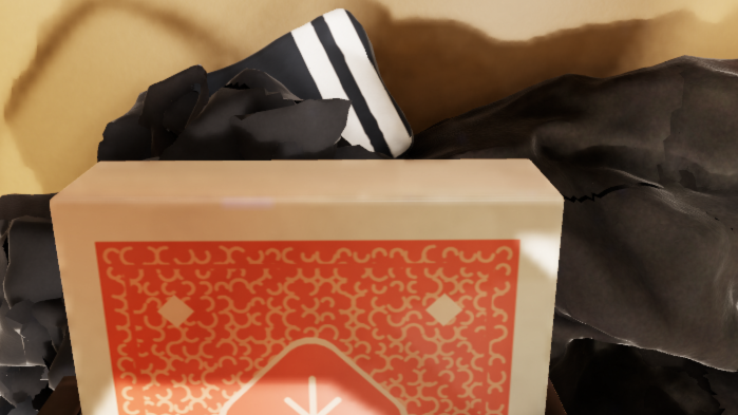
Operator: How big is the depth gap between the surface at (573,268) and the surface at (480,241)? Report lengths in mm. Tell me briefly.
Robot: Just about 224 millimeters.
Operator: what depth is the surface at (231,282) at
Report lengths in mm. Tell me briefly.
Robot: Maybe 94 millimeters.
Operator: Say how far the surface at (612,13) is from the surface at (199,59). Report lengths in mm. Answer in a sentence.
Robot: It comes to 237 millimeters.
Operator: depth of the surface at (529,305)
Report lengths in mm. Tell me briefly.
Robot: Around 96 millimeters.
